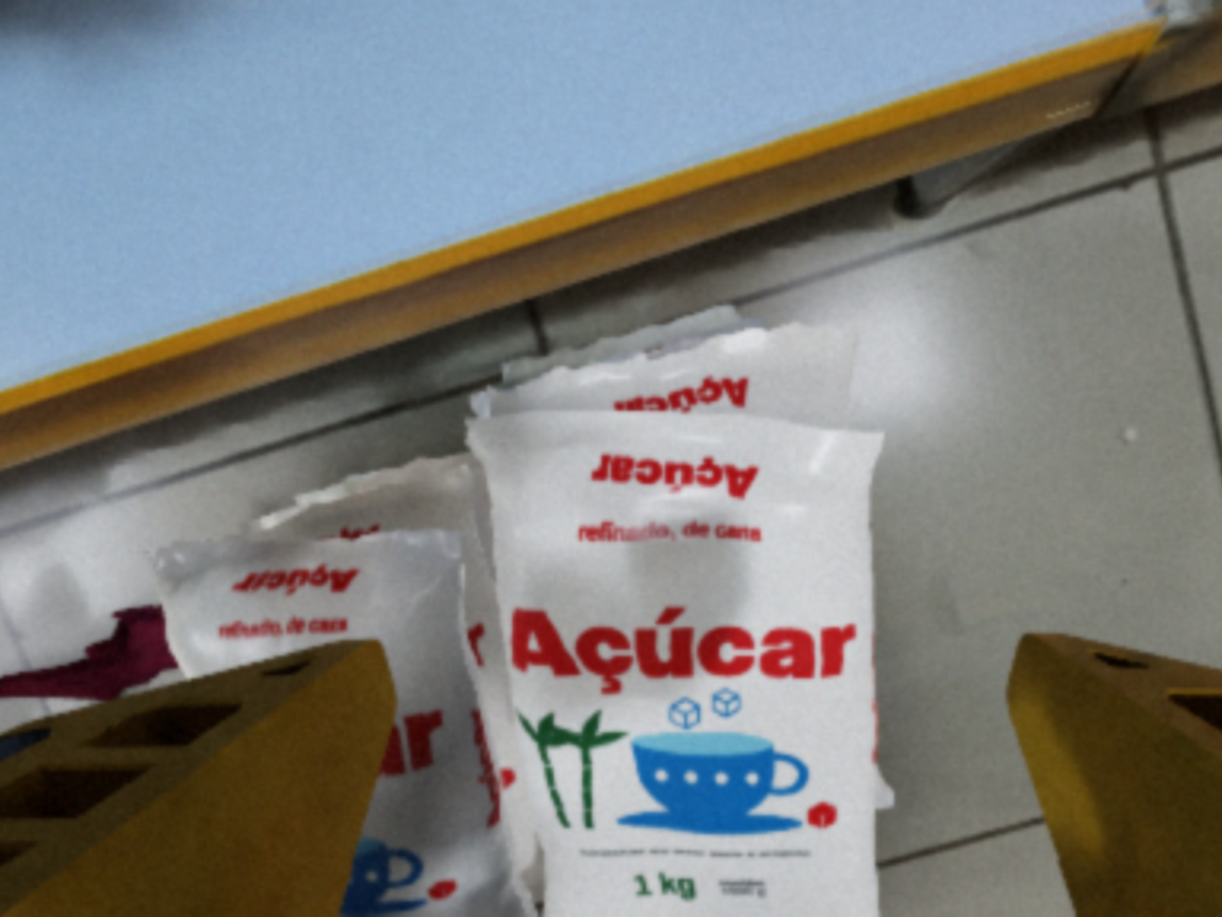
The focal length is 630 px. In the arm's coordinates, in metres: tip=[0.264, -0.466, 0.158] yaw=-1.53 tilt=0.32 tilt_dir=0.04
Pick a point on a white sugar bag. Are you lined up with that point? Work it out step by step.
White sugar bag: at (755, 772)
Going straight down, the gripper lands at: (693, 493)
Offset right in the image ≈ 0.023 m
Offset up in the image ≈ -0.108 m
Image right, in the arm's axes = (cos(yaw), sin(yaw)) = (cos(-1.53), sin(-1.53)) = (0.041, -0.999)
Image up, in the arm's axes = (-sin(yaw), cos(yaw)) = (0.999, 0.041)
Move = offset right × image right + offset up × image up = 0.023 × (0.041, -0.999) + (-0.108) × (0.999, 0.041) = (-0.107, -0.027) m
Goal = tip + move = (0.264, -0.466) + (-0.107, -0.027) = (0.157, -0.493) m
Length of the move = √((-0.107)² + (-0.027)²) = 0.110 m
Lined up (within 0.02 m)? 0.110 ≥ 0.02, so no
